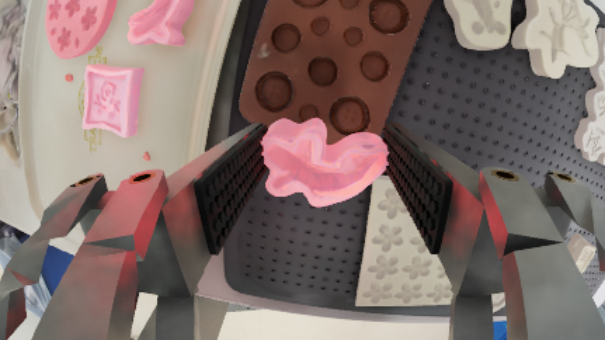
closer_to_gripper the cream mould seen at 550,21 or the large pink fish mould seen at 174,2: large pink fish mould
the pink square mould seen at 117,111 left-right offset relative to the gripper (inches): left by 7.1
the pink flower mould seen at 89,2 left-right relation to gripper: left
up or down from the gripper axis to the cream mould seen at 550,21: up
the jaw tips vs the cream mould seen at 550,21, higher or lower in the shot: lower
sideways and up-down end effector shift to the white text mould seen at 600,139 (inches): right by 11.4, then up by 0.2
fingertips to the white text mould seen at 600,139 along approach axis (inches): 2.7
